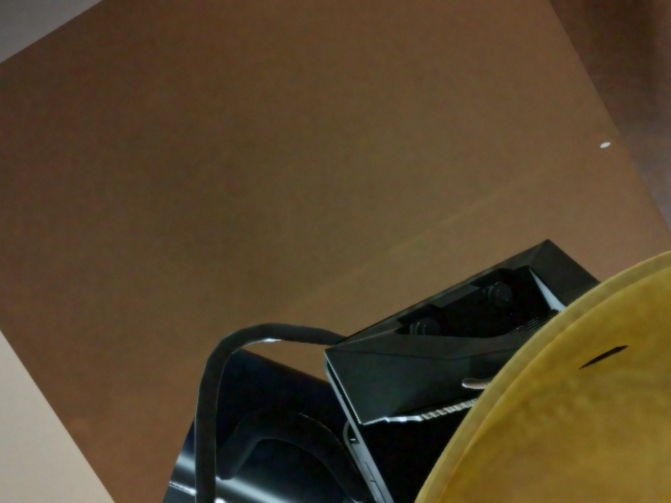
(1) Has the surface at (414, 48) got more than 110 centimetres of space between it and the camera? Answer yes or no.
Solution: No.
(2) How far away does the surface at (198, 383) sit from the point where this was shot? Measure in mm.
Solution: 924 millimetres.
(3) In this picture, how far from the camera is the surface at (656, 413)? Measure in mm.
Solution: 136 millimetres.
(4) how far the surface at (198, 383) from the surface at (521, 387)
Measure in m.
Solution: 0.845 metres.
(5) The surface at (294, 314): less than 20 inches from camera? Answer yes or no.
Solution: No.
